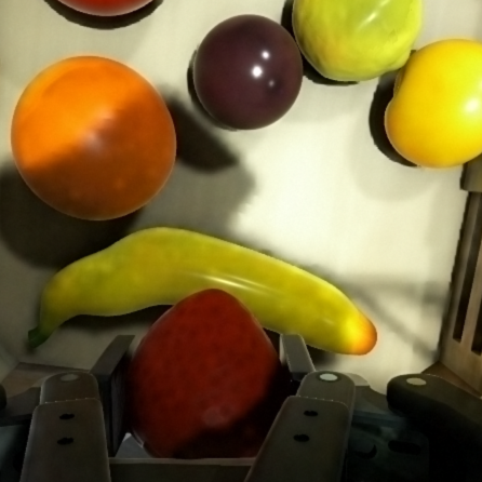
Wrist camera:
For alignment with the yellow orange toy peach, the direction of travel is right.
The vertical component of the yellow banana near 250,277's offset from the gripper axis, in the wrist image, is 11 millimetres up.
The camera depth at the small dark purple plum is 227 millimetres.
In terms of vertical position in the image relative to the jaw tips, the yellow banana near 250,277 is further up.
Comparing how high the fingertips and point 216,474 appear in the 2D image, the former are higher.
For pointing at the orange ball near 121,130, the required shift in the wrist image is up.
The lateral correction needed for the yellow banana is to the right.
